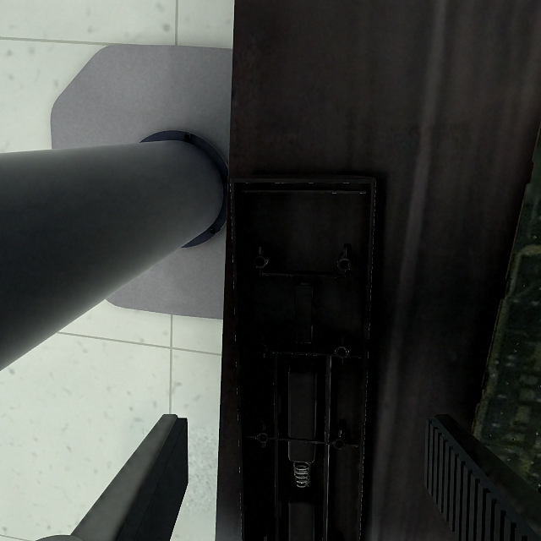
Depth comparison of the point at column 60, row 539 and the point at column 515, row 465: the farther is the point at column 515, row 465.
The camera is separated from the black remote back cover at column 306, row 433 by 0.183 metres.
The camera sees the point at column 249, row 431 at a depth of 0.188 metres.
